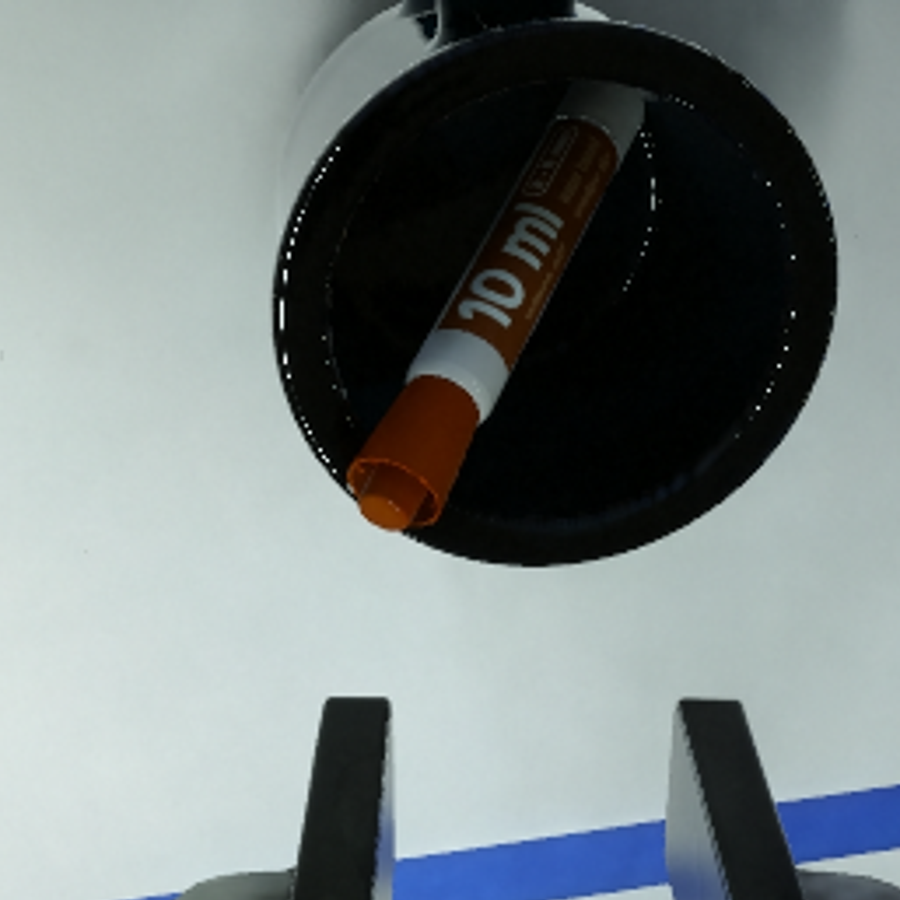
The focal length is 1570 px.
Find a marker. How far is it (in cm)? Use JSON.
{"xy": [600, 110], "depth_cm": 32.8}
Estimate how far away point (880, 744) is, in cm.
45.3
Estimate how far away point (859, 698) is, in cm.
44.5
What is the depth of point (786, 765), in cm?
45.1
